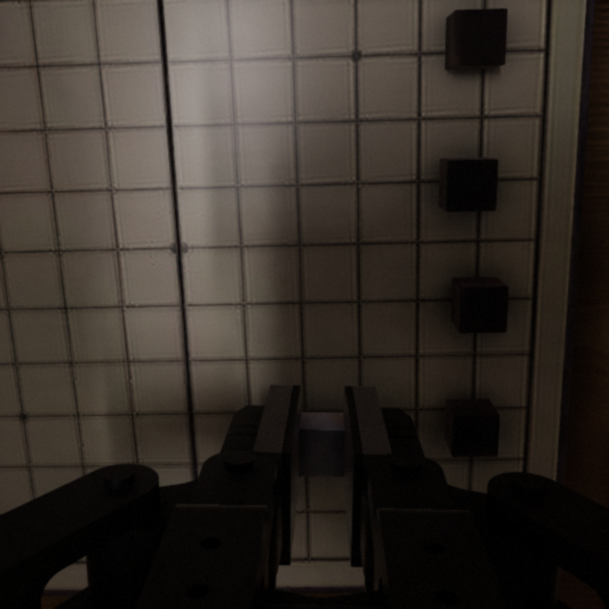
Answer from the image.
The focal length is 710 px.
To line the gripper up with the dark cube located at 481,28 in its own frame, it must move 3.4 inches up.
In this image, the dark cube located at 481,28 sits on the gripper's right.
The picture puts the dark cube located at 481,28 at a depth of 5.7 inches.
